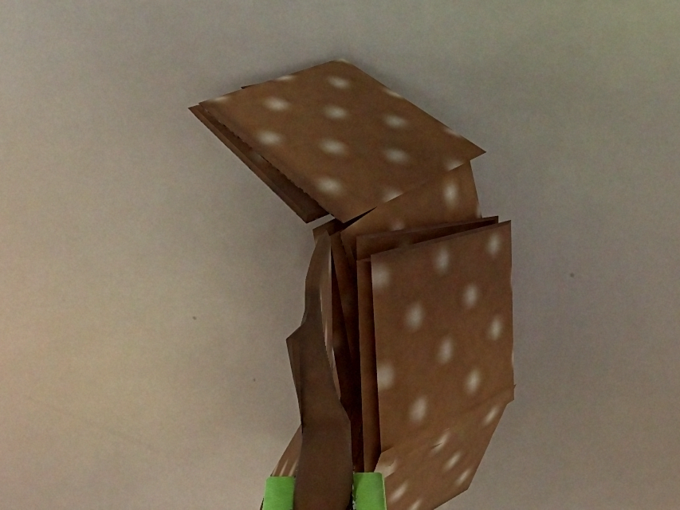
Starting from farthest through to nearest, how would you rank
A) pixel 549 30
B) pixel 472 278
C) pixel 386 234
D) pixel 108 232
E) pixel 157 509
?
pixel 157 509
pixel 108 232
pixel 549 30
pixel 472 278
pixel 386 234

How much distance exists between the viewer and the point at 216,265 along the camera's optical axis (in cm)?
36.5

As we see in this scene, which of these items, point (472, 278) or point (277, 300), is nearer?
point (472, 278)

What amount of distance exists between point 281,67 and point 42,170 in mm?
135

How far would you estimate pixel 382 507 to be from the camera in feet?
0.461

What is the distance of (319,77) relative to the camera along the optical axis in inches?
12.14

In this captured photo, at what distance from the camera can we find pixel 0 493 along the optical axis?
39.8cm

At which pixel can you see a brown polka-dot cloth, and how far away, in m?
(381, 273), 0.234 m

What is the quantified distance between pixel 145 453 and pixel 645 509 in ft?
0.965

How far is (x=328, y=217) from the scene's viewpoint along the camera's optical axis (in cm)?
35.9

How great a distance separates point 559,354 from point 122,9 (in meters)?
0.292

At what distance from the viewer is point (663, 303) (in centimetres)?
37.2

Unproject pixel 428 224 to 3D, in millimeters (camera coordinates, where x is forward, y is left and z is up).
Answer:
(270, -35, 12)

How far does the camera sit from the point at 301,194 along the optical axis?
0.253 meters

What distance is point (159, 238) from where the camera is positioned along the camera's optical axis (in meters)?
0.361

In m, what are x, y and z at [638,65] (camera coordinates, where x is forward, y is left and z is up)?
(0.342, -0.149, 0.095)

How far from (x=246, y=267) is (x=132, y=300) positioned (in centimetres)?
6.5

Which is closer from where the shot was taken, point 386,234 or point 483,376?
point 386,234
